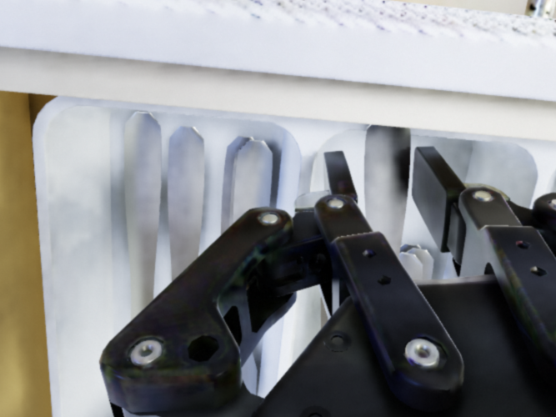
The side-to-side move that centers the gripper on the utensil @ (188, 230) is 8 centimeters left.
For the arm to point straight at the utensil @ (188, 230), its up/down shift in the gripper's own frame is 5 centimeters down.
In the gripper's forward direction, the gap from the tips to the utensil @ (188, 230) measures 4 centimeters.
